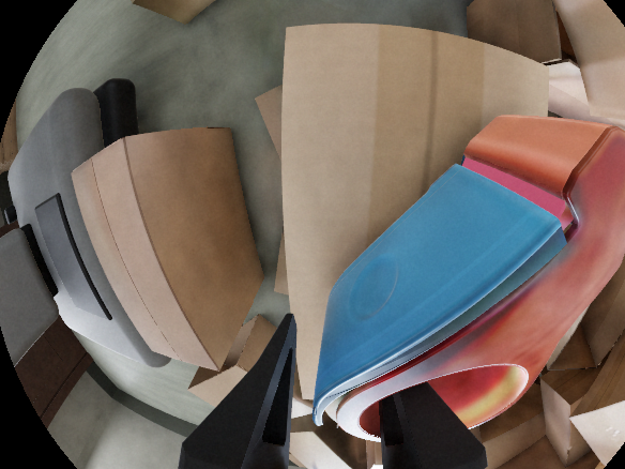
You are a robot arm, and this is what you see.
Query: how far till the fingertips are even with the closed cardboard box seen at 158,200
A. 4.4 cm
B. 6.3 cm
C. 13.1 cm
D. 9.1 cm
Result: D
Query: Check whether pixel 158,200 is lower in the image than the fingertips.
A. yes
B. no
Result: B
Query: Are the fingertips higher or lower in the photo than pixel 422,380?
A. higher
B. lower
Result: A
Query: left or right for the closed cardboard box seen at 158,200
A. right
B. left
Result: B
